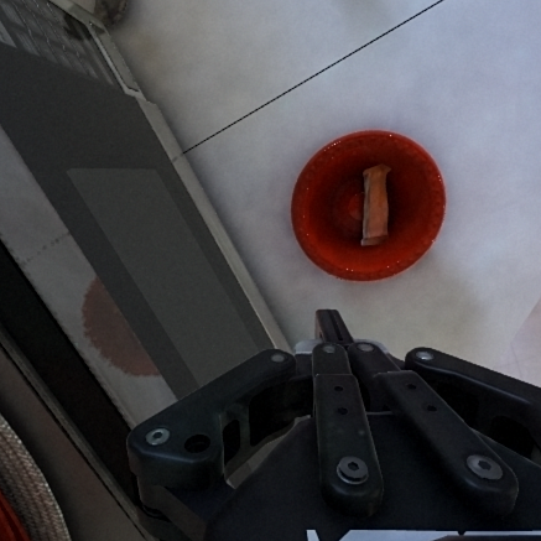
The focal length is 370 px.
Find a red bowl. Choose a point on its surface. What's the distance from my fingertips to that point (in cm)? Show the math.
Where the fingertips would meet: at (324, 332), depth ≈ 17.4 cm
Red bowl: at (334, 173), depth ≈ 38.6 cm
Forward = object depth − fingertip depth = 38.6 − 17.4 = 21.2 cm
Right of the fingertips ≈ 4.6 cm
Down from the fingertips ≈ -14.3 cm
Total distance = √(forward² + right² + down²) = √(21.2² + 4.6² + (-14.3)²) = 26.0 cm
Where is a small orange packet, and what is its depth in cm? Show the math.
Position in the image: (373, 190)
Edge pixels: (375, 245), (377, 166)
Size in the image = √((377 − 375)² + (245 − 166)²) = 79 px
True size ≈ 8.3 cm
Distance = focal length × true size ÷ size in the image = 370 × 8.3 ÷ 79 = 38.9 cm
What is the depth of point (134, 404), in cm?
18.2
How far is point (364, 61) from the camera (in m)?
0.36
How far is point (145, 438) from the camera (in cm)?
8.5
